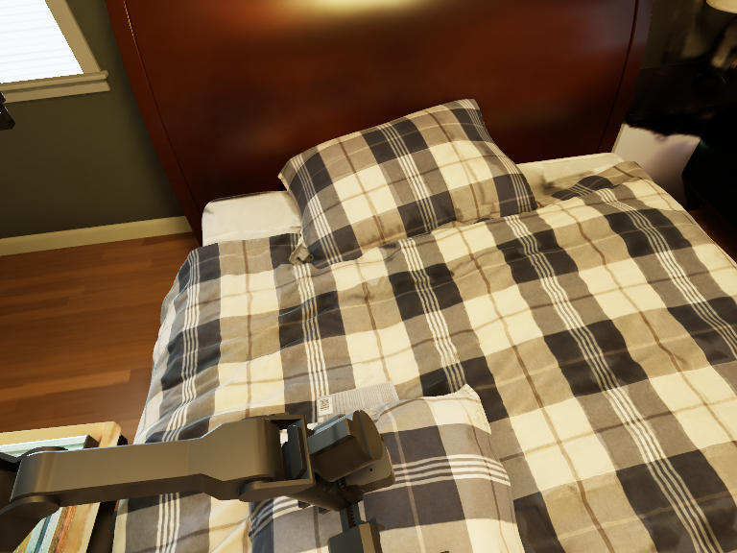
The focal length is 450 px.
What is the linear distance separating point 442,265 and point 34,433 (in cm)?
96.1

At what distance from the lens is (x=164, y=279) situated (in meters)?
2.142

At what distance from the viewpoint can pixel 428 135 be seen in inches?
54.46

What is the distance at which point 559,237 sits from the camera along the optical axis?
1.199m

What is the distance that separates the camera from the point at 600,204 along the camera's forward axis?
1.277 metres

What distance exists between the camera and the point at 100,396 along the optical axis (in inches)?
68.83

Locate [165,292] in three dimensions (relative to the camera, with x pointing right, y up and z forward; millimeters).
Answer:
(-935, -73, 2088)

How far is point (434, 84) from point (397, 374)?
0.999 m

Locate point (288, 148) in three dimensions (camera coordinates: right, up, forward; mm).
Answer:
(-282, 452, 1598)

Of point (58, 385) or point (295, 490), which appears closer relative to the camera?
point (295, 490)

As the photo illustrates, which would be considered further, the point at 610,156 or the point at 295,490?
the point at 610,156

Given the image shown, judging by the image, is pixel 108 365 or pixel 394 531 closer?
pixel 394 531

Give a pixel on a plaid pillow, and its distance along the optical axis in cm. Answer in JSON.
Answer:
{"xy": [473, 180], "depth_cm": 133.8}

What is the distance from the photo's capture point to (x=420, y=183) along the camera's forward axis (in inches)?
52.14

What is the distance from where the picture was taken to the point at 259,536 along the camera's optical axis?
74.4 cm

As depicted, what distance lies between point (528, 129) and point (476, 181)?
0.477 metres

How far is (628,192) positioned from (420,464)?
102.4 centimetres

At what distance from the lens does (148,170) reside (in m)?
2.085
